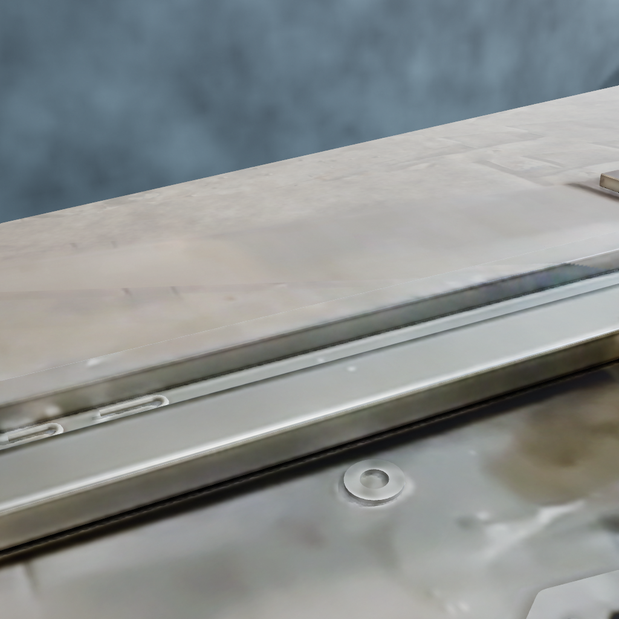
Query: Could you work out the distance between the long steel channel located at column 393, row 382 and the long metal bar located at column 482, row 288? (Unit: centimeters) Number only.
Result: 13.5
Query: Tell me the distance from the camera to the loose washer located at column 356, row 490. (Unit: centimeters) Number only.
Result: 30.9
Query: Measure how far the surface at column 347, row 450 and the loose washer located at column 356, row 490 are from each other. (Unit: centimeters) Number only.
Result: 3.1
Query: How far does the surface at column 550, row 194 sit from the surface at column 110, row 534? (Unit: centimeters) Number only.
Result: 49.6
